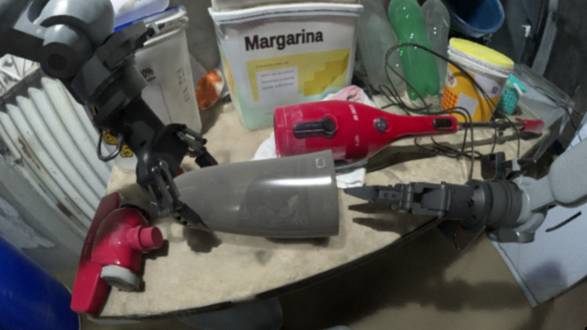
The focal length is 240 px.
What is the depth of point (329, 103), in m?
0.35
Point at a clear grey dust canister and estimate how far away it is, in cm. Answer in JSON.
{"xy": [222, 198], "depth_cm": 25.1}
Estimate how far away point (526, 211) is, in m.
0.21
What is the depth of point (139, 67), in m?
0.30
